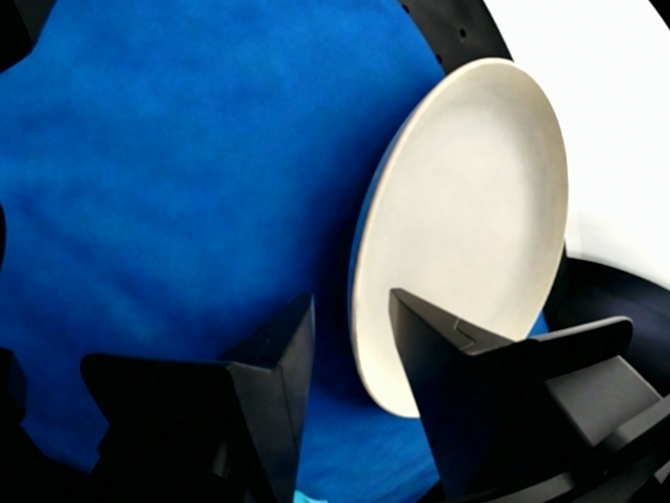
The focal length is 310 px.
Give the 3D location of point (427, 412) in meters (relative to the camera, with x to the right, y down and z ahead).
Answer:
(0.025, 0.044, 0.075)

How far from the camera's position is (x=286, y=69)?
9.3cm

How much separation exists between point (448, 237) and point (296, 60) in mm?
114

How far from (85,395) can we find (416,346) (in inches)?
4.96

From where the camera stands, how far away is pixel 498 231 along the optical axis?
0.182 meters

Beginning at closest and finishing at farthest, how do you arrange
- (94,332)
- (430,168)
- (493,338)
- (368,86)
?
(493,338), (94,332), (368,86), (430,168)

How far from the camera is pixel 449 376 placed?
0.063 metres

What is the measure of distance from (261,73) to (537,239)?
8.71 inches

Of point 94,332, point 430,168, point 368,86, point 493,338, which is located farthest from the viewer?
point 430,168

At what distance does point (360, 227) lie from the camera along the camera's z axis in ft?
0.321

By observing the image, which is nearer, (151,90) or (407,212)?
(151,90)

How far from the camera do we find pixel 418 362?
0.081 meters

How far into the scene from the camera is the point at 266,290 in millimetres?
115

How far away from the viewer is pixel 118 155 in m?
0.076

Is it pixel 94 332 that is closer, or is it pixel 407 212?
pixel 94 332

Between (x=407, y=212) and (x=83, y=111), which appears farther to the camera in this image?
(x=407, y=212)

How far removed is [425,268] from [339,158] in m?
0.074

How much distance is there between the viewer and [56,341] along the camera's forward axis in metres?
0.077

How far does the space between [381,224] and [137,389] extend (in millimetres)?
109

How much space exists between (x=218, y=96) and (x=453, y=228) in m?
0.128

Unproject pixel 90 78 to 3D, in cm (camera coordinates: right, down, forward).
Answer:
(-7.4, -5.2, 6.3)

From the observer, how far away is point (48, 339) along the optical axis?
0.075 metres

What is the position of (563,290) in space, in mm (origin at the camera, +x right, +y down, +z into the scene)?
(290, 49, 319)
